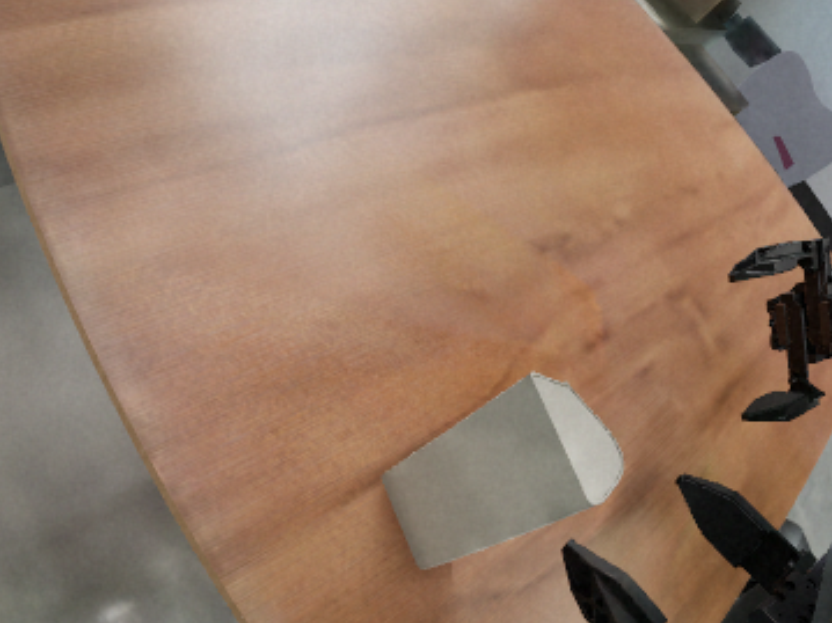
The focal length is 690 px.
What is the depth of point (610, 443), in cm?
31.7
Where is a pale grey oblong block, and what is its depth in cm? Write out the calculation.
Pixel: (469, 468)
Edge pixels: (477, 409), (528, 532)
Apparent size = √((528 − 477)² + (532 − 409)²) = 133 px
Physical size ≈ 6.7 cm
Distance = focal length × physical size / apparent size = 690 × 6.7 / 133 = 34.8 cm
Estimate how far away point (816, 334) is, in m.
0.422
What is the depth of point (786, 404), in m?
0.400
